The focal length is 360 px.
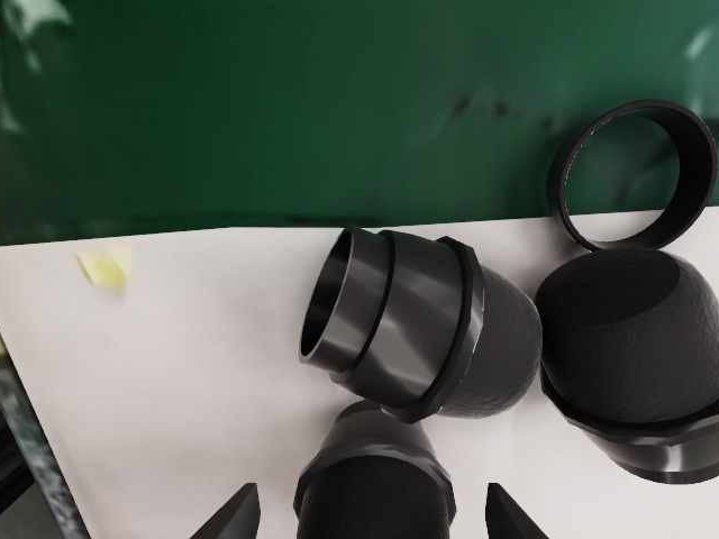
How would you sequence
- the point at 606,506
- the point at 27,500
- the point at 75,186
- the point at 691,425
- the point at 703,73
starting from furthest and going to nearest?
1. the point at 27,500
2. the point at 606,506
3. the point at 75,186
4. the point at 703,73
5. the point at 691,425

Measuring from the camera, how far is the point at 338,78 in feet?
0.355

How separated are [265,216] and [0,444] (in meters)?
0.570

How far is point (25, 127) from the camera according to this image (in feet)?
0.397

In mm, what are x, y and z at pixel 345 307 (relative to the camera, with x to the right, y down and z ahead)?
(-3, 8, 76)

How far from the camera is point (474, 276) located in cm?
8.1

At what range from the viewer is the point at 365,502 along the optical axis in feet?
0.308

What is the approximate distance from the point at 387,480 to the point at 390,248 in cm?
6.4

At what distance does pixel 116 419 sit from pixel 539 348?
0.526ft

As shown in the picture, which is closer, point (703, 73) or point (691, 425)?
point (691, 425)

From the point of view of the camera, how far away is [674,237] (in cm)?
10.0

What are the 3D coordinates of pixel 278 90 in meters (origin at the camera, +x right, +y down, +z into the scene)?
(-0.024, -0.054, 0.111)

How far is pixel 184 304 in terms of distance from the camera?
0.133 m

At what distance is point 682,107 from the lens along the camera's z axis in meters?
0.091

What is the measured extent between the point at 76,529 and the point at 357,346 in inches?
7.58

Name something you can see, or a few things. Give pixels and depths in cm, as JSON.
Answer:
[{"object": "black ring", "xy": [682, 207], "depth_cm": 10.2}]

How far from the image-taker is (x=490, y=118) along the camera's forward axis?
0.108 m

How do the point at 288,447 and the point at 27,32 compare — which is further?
the point at 288,447
